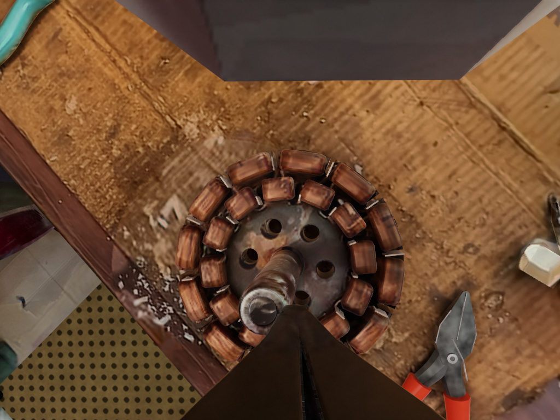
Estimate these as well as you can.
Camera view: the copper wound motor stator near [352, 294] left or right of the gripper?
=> right
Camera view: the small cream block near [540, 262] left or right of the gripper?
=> right
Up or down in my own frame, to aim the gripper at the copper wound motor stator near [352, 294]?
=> down
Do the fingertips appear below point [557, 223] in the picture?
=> yes
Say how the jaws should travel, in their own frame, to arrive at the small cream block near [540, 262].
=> 6.1 inches right, 1.3 inches down, 4.1 inches forward
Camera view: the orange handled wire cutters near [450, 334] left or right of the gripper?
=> right
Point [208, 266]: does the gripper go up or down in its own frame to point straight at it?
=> down
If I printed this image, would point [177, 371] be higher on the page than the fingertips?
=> no
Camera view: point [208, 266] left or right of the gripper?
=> left
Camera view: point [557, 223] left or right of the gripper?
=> right
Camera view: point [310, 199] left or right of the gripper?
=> right
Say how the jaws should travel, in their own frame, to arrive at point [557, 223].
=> 6.7 inches right, 0.5 inches down, 4.6 inches forward
